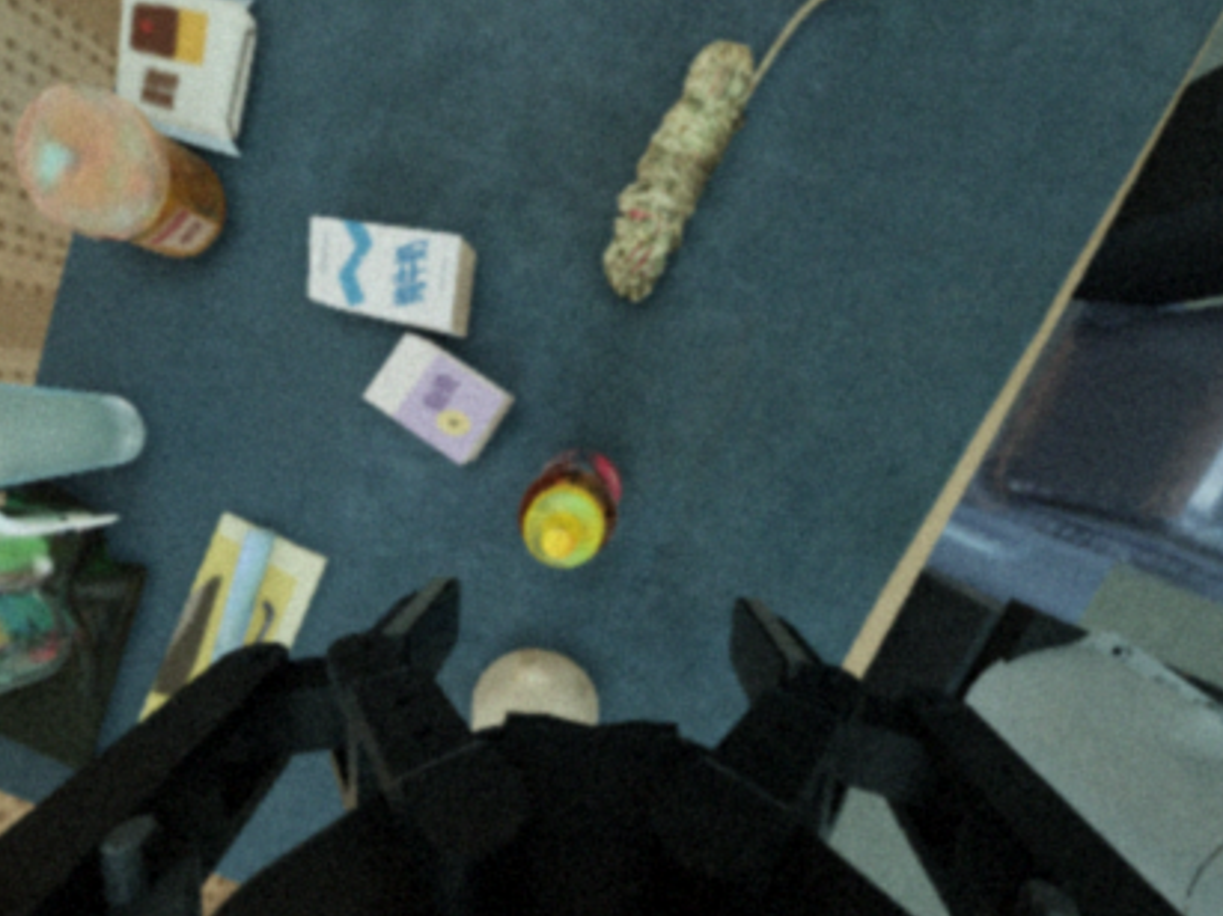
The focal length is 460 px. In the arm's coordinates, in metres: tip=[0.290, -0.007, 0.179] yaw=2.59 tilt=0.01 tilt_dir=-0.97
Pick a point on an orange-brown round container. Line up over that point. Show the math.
Orange-brown round container: pixel (194, 206)
Going straight down, the gripper lands at: (600, 526)
Gap right in the picture: about -0.311 m
Gap up in the picture: about 0.190 m
Picture right, in the arm's axes = (cos(yaw), sin(yaw)) = (cos(2.59), sin(2.59)) = (-0.852, 0.524)
Picture up, in the arm's axes = (-sin(yaw), cos(yaw)) = (-0.524, -0.852)
Move = gap right * picture right + gap up * picture up = -0.311 * (-0.852, 0.524) + 0.190 * (-0.524, -0.852) = (0.165, -0.325) m
Target = tip + move = (0.290, -0.007) + (0.165, -0.325) = (0.455, -0.332) m
Distance to move = sqrt(0.165^2 + (-0.325)^2) = 0.364 m
Already lined up (within 0.02 m)? 0.364 >= 0.02, so no
